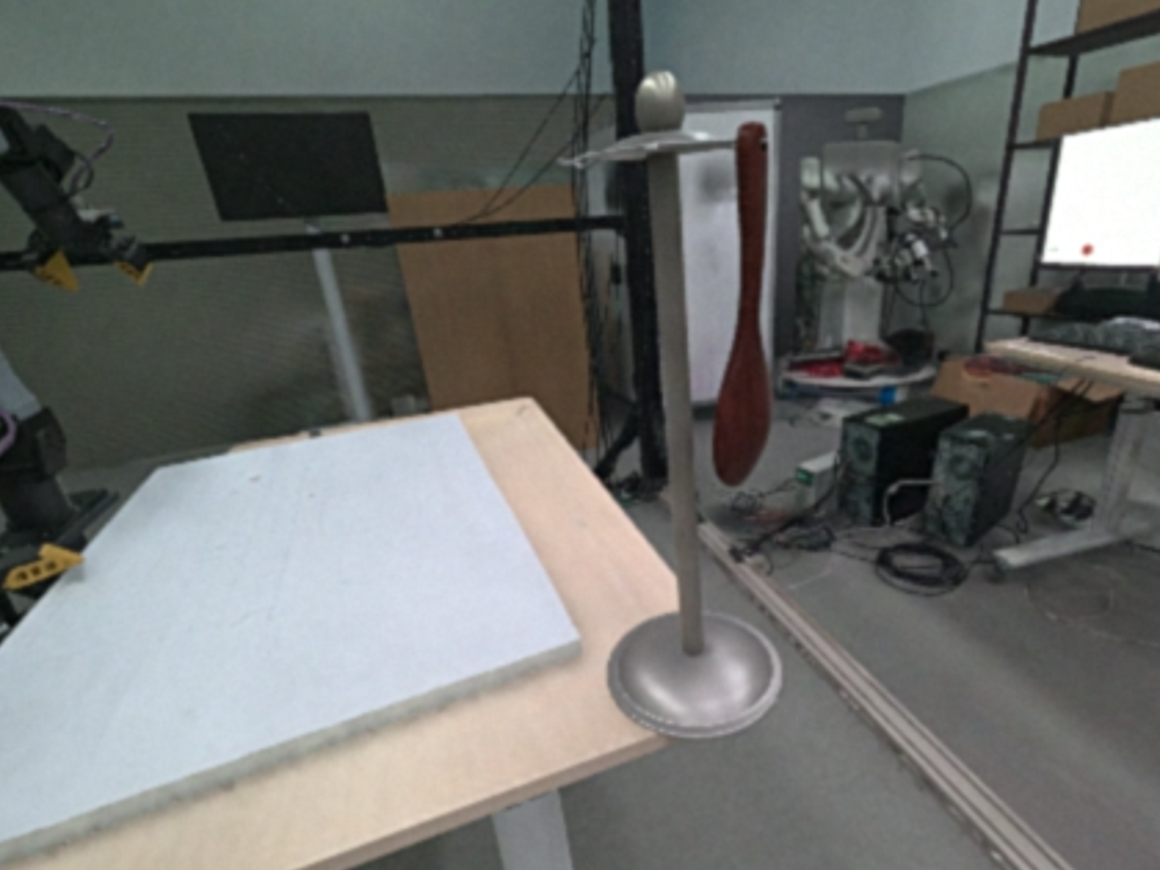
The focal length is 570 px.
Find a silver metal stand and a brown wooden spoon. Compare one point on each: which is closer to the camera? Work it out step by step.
Silver metal stand: at (727, 683), depth ≈ 45.6 cm
Brown wooden spoon: at (744, 423), depth ≈ 35.2 cm
Comparison: 35.2 < 45.6
Closer to the camera: brown wooden spoon
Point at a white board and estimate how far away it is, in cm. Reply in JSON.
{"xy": [75, 711], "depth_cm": 46.9}
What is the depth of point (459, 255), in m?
2.358
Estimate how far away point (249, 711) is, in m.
0.456
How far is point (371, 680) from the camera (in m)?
0.479
